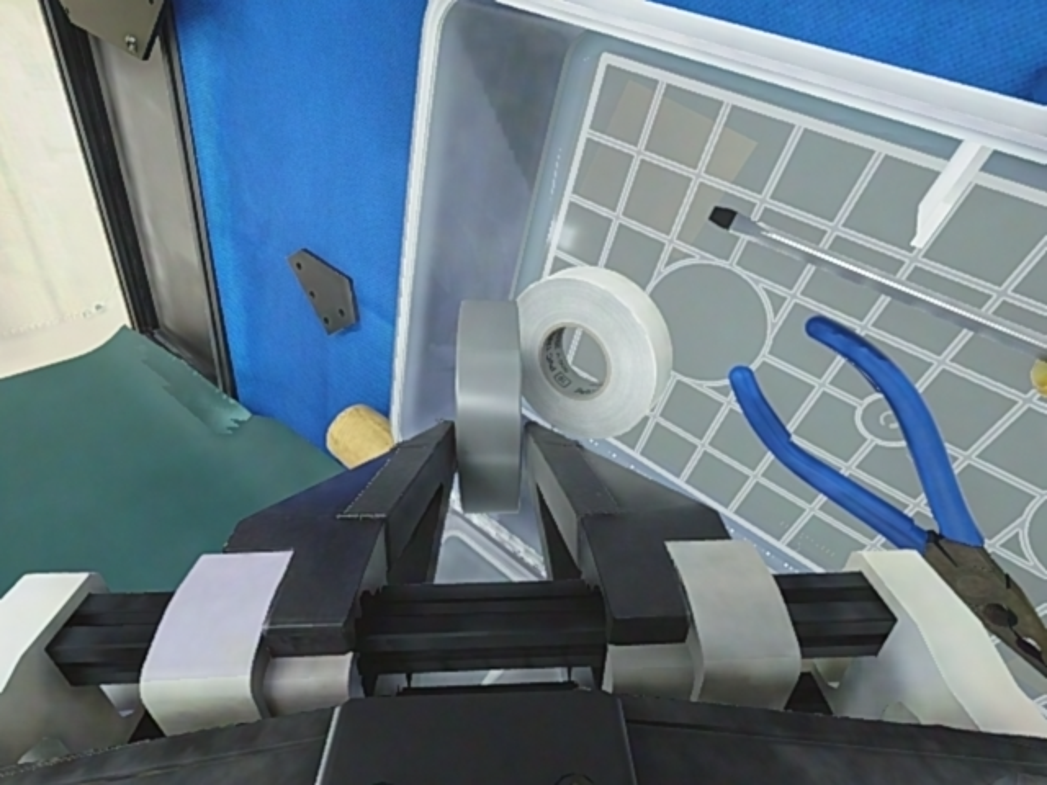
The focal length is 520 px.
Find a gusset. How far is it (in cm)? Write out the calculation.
Location: (332, 305)
Edges: (309, 250), (350, 325)
Span in the image = √((350 − 309)² + (325 − 250)²) = 85 px
Real span ≈ 5.4 cm
Distance = focal length × real span ÷ span in the image = 520 × 5.4 ÷ 85 = 33.0 cm
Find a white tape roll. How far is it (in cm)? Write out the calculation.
Location: (581, 398)
Edges: (591, 266), (600, 438)
Span in the image = √((600 − 591)² + (438 − 266)²) = 172 px
Real span ≈ 7.3 cm
Distance = focal length × real span ÷ span in the image = 520 × 7.3 ÷ 172 = 22.1 cm
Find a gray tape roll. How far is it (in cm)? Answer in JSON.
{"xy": [493, 417], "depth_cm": 14.8}
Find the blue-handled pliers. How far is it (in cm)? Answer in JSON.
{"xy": [966, 545], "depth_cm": 16.7}
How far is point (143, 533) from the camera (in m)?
0.39
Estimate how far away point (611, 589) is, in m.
0.07
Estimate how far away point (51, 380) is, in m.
0.49
